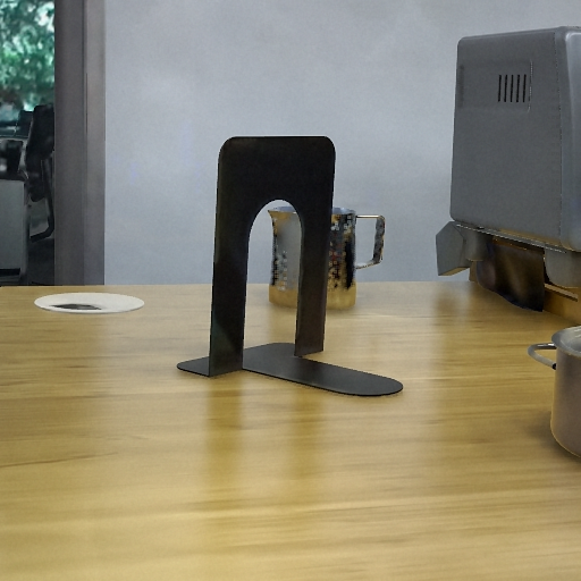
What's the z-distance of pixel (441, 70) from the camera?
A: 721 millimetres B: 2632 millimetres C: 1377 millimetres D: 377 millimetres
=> C: 1377 millimetres
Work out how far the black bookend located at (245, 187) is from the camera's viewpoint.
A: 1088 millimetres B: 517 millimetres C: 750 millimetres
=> C: 750 millimetres
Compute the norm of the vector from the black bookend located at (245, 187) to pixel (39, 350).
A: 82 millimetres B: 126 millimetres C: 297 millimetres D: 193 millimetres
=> D: 193 millimetres
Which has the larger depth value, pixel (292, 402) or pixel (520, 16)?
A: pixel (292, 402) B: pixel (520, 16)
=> B: pixel (520, 16)
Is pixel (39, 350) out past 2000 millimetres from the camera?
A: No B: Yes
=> A: No
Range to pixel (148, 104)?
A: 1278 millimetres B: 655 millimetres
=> A: 1278 millimetres
